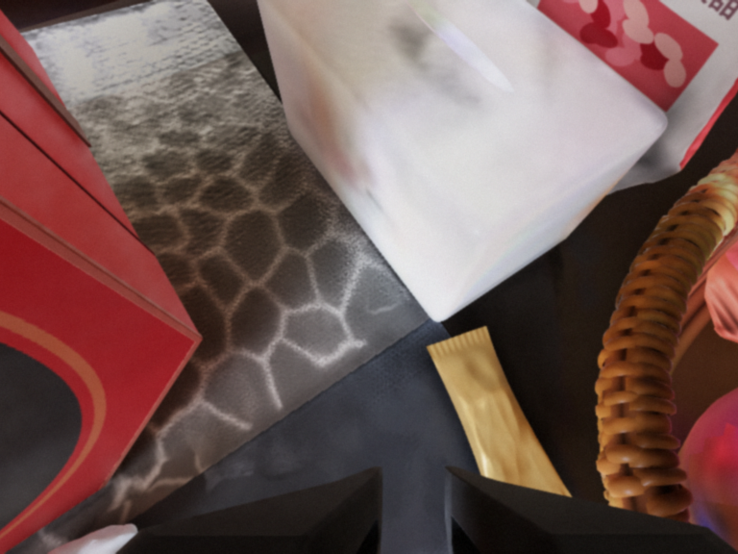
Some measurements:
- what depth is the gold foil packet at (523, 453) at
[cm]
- 16.0 cm or so.
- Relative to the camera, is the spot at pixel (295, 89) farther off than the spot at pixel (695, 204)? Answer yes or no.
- yes
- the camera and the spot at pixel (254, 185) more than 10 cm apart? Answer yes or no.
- yes
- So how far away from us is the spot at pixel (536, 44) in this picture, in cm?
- Somewhere near 15.2 cm.
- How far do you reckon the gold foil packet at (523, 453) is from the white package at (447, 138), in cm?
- That's roughly 13.9 cm.
